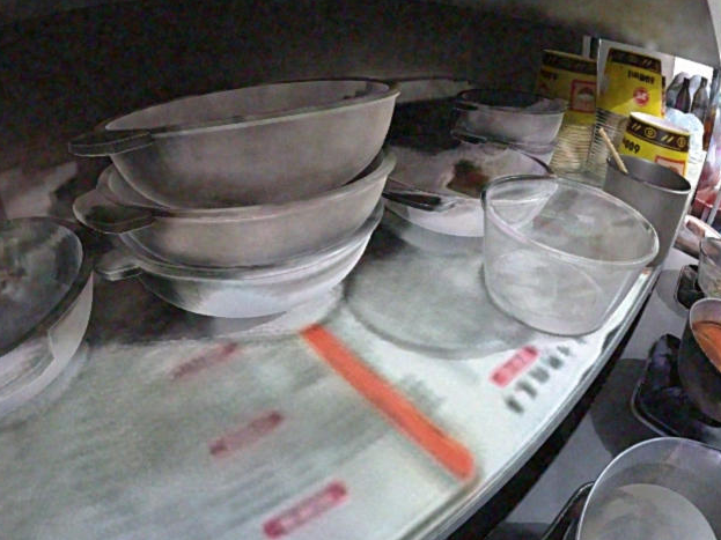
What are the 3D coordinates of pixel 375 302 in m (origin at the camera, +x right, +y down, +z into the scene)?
(0.011, 0.023, 0.294)

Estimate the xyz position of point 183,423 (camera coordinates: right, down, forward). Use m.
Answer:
(-0.091, 0.085, 0.194)

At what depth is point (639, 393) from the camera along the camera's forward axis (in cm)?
42.9

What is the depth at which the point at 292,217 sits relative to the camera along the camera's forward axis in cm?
19.9

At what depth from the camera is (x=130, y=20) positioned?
0.278 meters

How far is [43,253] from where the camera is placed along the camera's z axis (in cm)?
25.0

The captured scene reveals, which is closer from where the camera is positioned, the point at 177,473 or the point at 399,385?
the point at 177,473

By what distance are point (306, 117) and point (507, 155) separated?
342 mm

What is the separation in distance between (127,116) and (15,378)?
0.700 feet

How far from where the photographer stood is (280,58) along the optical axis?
1.328 ft

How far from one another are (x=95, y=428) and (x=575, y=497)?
0.417 meters

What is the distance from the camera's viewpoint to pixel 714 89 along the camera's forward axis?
0.734m

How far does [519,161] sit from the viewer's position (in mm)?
436

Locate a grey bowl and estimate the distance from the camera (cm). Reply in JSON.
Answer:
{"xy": [256, 156], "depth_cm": 18.1}

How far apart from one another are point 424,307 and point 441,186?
0.217 metres

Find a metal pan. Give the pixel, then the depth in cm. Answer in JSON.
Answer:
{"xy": [640, 518], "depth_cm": 25.4}

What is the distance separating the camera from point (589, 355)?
251 mm

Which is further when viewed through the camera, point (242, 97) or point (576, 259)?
point (242, 97)

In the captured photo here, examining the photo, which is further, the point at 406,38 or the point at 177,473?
the point at 406,38
